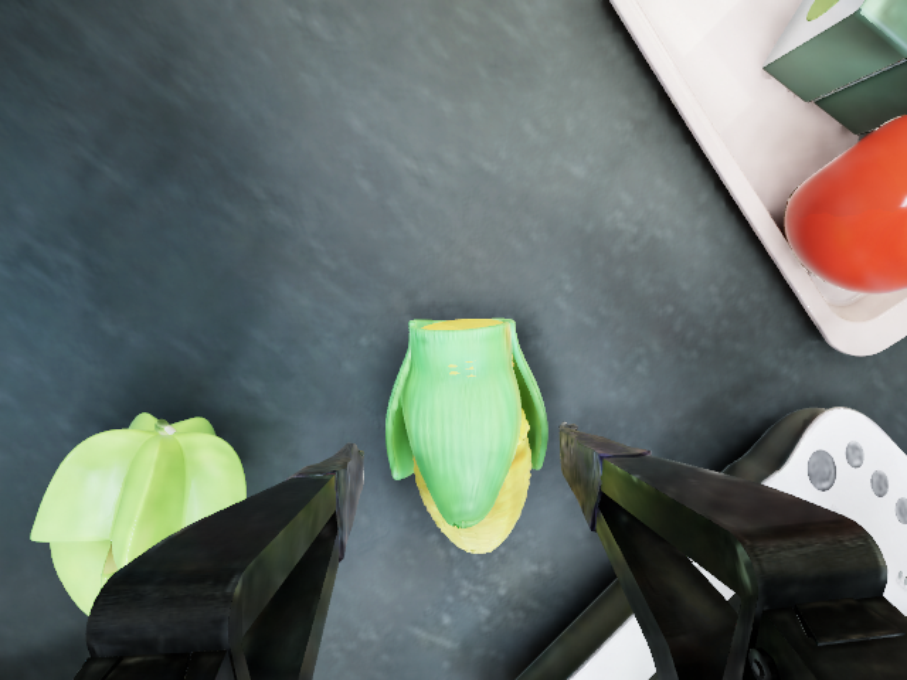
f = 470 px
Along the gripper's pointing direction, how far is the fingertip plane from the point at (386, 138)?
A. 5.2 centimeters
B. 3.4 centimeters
A.
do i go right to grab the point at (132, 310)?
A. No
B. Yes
A.
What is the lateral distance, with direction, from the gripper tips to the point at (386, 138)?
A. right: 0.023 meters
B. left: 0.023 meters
B.
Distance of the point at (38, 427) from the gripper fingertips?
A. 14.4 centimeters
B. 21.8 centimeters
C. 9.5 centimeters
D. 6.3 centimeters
A.
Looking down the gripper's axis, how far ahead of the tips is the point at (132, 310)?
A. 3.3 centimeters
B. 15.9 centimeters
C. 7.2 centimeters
A.
